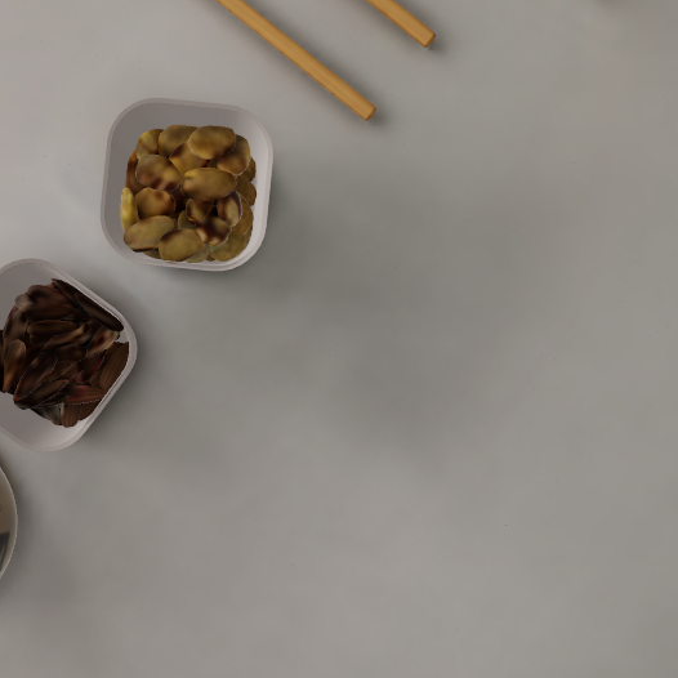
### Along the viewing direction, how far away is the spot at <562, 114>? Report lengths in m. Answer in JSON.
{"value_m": 0.551}

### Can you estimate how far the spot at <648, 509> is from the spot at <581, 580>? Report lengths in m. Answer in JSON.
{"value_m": 0.042}

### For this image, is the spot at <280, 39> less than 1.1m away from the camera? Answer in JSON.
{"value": true}

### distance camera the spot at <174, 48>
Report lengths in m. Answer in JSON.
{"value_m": 0.540}

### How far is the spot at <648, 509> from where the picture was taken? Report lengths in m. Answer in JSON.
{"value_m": 0.552}

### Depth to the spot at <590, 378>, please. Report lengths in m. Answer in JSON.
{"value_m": 0.551}

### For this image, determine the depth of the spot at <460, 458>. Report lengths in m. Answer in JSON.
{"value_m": 0.547}

